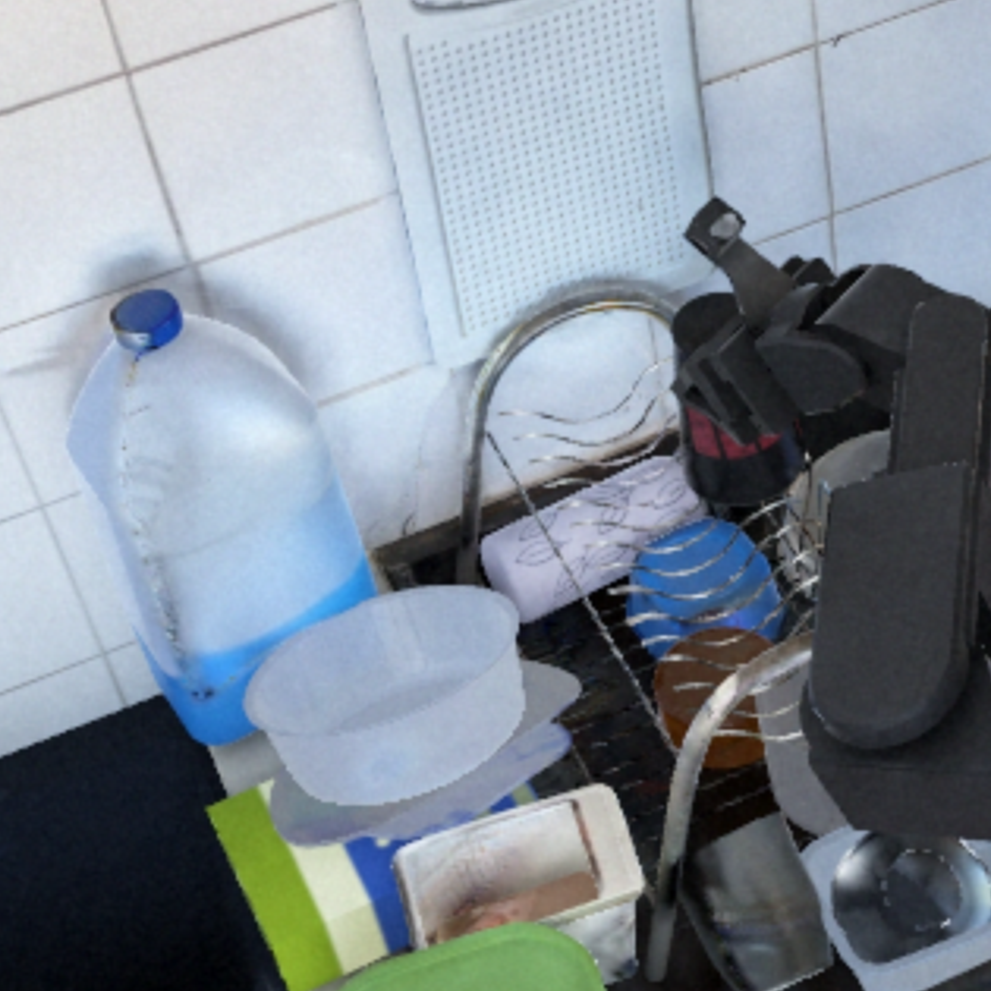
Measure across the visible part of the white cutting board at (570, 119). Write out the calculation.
Physical size ≈ 22.3 cm
Opposite edges: (390, 157), (701, 92)
Apparent size = √((701 - 390)² + (157 - 92)²) = 318 px
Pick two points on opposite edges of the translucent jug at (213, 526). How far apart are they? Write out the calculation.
Physical size ≈ 16.2 cm
Opposite edges: (107, 565), (339, 481)
Apparent size = √((339 - 107)² + (565 - 481)²) = 247 px
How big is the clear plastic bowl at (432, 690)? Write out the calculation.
Physical size ≈ 16.7 cm
Opposite edges: (280, 755), (515, 637)
Apparent size = √((515 - 280)² + (755 - 637)²) = 263 px
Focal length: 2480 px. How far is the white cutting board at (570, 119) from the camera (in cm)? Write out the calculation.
Depth = focal length × physical size / apparent size = 2480 × 22.3 / 318 = 173.9 cm
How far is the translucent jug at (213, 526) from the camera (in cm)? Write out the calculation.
Depth = focal length × physical size / apparent size = 2480 × 16.2 / 247 = 162.7 cm
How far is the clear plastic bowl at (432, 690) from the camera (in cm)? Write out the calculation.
Depth = focal length × physical size / apparent size = 2480 × 16.7 / 263 = 157.5 cm
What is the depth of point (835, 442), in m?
1.962
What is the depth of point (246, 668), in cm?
168.2
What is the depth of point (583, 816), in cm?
153.3
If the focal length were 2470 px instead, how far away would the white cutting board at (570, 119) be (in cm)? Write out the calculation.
Depth = focal length × physical size / apparent size = 2470 × 22.3 / 318 = 173.2 cm
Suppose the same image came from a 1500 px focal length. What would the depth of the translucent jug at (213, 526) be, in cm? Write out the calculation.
Depth = focal length × physical size / apparent size = 1500 × 16.2 / 247 = 98.4 cm
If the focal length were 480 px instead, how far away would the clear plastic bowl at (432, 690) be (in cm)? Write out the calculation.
Depth = focal length × physical size / apparent size = 480 × 16.7 / 263 = 30.5 cm
